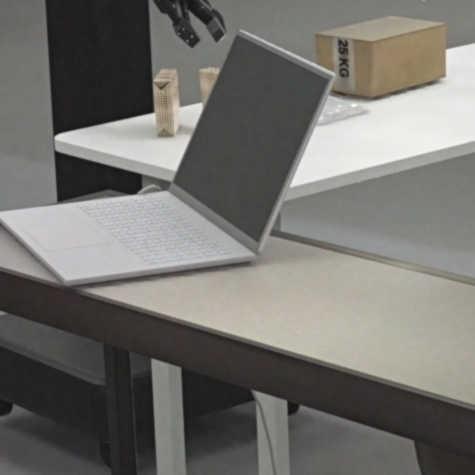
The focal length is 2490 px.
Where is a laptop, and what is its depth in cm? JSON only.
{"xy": [214, 204], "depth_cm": 319.7}
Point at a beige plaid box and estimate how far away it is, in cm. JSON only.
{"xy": [166, 103], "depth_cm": 434.0}
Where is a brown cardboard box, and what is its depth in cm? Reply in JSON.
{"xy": [384, 52], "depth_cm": 458.4}
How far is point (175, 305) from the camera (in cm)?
288.0
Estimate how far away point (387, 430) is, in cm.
259.2
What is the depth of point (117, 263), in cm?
301.4
